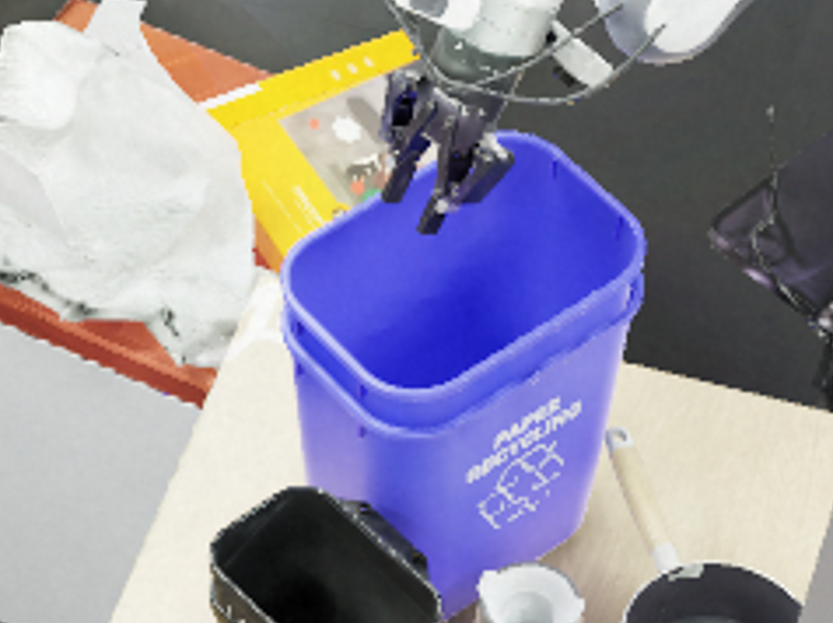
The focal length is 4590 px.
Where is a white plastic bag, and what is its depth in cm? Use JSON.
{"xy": [85, 239], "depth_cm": 435.3}
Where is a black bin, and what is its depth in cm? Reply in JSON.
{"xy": [281, 558], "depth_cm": 386.3}
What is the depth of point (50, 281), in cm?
437.1
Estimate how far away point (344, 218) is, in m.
3.83
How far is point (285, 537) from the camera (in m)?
3.85
